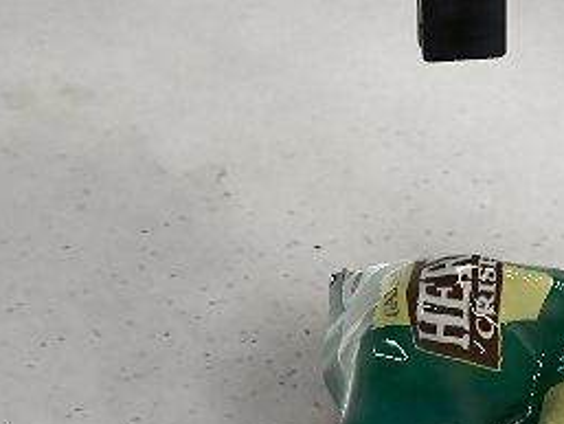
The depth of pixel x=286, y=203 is 0.84 m.
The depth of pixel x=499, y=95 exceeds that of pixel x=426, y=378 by 0.30 m.
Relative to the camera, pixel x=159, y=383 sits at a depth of 0.73 m.
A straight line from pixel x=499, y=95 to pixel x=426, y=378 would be 0.32 m long.
